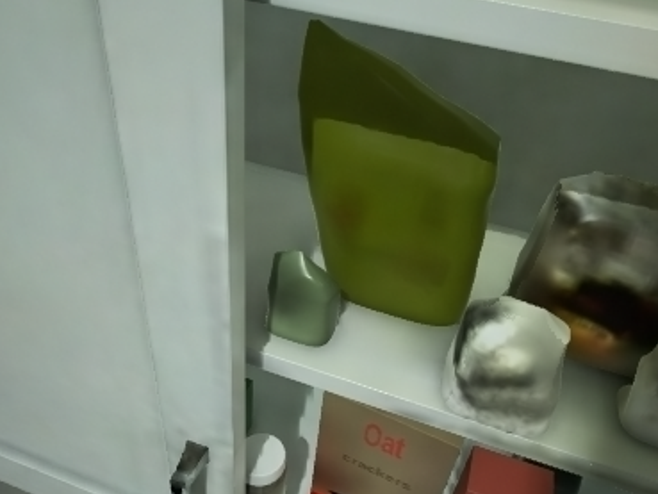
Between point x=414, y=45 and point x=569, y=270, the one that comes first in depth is point x=569, y=270.
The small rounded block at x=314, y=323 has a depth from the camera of 383mm.
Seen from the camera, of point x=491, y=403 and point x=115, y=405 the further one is point x=115, y=405.
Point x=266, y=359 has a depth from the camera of 384mm.
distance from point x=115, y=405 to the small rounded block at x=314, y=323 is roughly 172mm
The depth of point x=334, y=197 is 394mm.
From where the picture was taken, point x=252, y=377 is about 691mm away.
